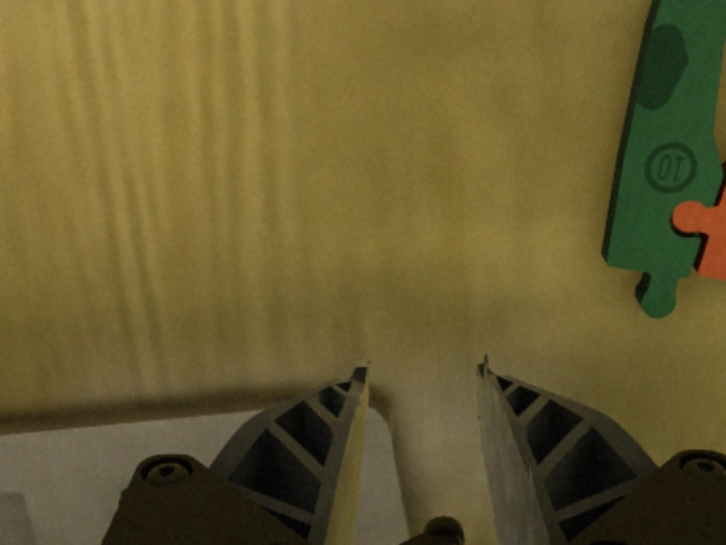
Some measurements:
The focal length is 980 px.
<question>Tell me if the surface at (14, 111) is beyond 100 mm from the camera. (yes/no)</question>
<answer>yes</answer>
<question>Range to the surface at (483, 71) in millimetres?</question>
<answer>190 mm</answer>
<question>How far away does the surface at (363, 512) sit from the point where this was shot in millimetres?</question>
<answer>220 mm</answer>
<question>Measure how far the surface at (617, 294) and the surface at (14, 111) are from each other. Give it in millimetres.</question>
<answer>128 mm</answer>
